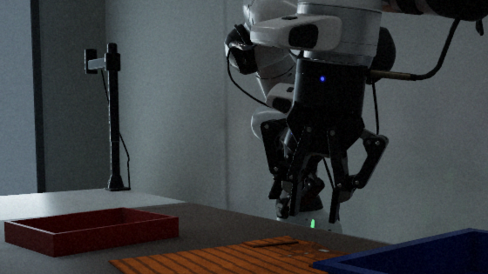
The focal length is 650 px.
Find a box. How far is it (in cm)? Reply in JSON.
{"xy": [37, 231], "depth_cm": 122.9}
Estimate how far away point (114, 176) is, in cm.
225.7
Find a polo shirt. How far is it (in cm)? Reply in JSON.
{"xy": [216, 264], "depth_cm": 110.7}
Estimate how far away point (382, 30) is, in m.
1.09
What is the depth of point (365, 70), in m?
0.68
